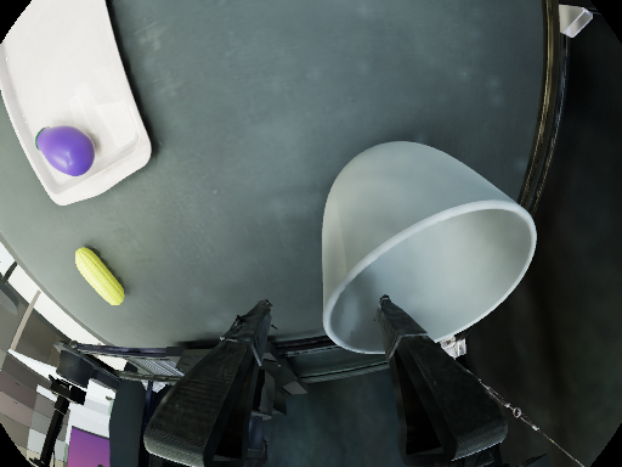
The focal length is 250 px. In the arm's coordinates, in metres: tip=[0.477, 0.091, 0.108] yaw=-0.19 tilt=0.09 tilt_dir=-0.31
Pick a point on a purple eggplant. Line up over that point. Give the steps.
Purple eggplant: at (63, 146)
Where the gripper would land: (322, 278)
Error right in the picture ≈ -0.175 m
Error up in the picture ≈ 0.079 m
Picture right, in the arm's axes = (cos(yaw), sin(yaw)) = (cos(-0.19), sin(-0.19)) = (0.982, -0.189)
Picture up, in the arm's axes = (-sin(yaw), cos(yaw)) = (0.189, 0.982)
Move = error right × picture right + error up × picture up = -0.175 × (0.982, -0.189) + 0.079 × (0.189, 0.982) = (-0.157, 0.111) m
Target = tip + move = (0.477, 0.091) + (-0.157, 0.111) = (0.320, 0.202) m
Distance to move = √((-0.157)² + 0.111²) = 0.192 m
Lined up to begin with (within 0.02 m)? 0.192 ≥ 0.02, so no
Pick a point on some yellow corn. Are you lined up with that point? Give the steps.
Yellow corn: at (106, 288)
Where the gripper would land: (322, 278)
Error right in the picture ≈ -0.239 m
Error up in the picture ≈ -0.088 m
Picture right, in the arm's axes = (cos(yaw), sin(yaw)) = (cos(-0.19), sin(-0.19)) = (0.982, -0.189)
Picture up, in the arm's axes = (-sin(yaw), cos(yaw)) = (0.189, 0.982)
Move = error right × picture right + error up × picture up = -0.239 × (0.982, -0.189) + (-0.088) × (0.189, 0.982) = (-0.251, -0.041) m
Target = tip + move = (0.477, 0.091) + (-0.251, -0.041) = (0.226, 0.050) m
Distance to move = √((-0.251)² + (-0.041)²) = 0.254 m
Lined up (within 0.02 m)? 0.254 ≥ 0.02, so no
